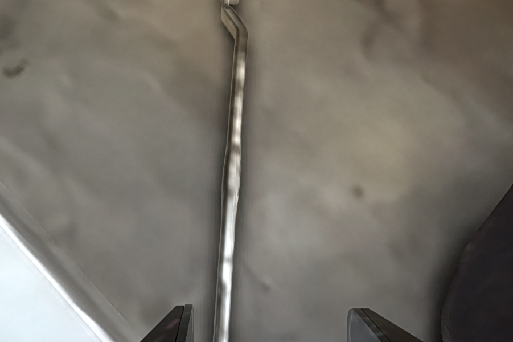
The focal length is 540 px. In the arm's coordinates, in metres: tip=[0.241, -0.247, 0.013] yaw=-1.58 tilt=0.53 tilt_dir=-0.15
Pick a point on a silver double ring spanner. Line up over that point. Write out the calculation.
Silver double ring spanner: pixel (225, 293)
Going straight down, the gripper lands at: (225, 330)
Gap right in the image ≈ 0.000 m
Gap up in the image ≈ 0.011 m
Image right, in the arm's axes = (cos(yaw), sin(yaw)) = (cos(-1.58), sin(-1.58)) = (-0.009, -1.000)
Image up, in the arm's axes = (-sin(yaw), cos(yaw)) = (1.000, -0.009)
Move = gap right * image right + gap up * image up = 0.000 * (-0.009, -1.000) + 0.011 * (1.000, -0.009) = (0.011, 0.000) m
Goal = tip + move = (0.241, -0.247) + (0.011, 0.000) = (0.252, -0.247) m
Distance to move = sqrt(0.011^2 + 0.000^2) = 0.011 m
Already lined up (within 0.02 m)? 0.011 < 0.02, so yes
